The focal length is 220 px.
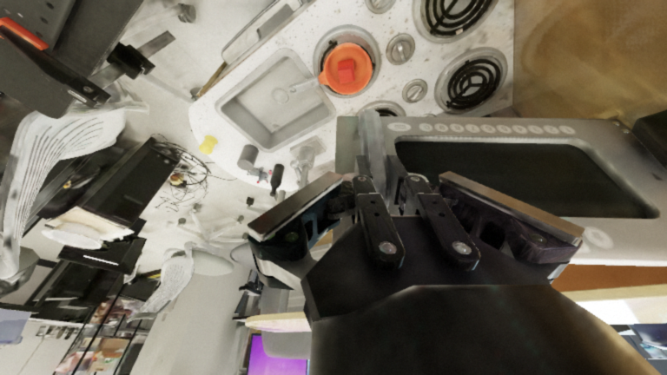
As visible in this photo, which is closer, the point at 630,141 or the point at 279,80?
the point at 630,141

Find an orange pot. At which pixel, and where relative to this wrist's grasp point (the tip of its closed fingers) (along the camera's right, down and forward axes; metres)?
(360, 62), offset (0.020, -0.221, 0.243)

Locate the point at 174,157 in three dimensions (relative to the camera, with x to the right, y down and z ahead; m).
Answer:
(-0.992, -0.186, 1.352)

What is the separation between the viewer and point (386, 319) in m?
0.04

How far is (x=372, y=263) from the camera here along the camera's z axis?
0.08 m

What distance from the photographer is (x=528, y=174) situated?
20.4 centimetres

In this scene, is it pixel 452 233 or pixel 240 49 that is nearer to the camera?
pixel 452 233

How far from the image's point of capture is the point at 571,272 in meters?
0.29

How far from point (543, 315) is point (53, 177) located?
177.8 cm

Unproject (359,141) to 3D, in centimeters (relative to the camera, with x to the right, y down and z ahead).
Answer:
(2.6, -4.7, 22.2)

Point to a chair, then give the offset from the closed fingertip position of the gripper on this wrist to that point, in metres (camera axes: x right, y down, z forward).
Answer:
(190, 256), offset (-1.141, 0.552, 1.516)

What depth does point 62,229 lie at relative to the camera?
41.36 inches

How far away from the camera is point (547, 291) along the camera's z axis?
0.04 meters

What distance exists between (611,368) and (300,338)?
5.936 ft

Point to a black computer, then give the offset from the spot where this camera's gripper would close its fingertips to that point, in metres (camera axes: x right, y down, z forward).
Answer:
[142, 176], offset (-1.114, -0.045, 1.062)

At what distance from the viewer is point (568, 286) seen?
281mm

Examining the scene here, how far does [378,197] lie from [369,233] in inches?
0.98

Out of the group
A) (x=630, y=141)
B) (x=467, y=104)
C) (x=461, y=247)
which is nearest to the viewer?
(x=461, y=247)

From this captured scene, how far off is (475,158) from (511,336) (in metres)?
0.22

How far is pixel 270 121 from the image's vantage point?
2.056ft

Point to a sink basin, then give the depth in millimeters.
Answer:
(260,102), 582 millimeters
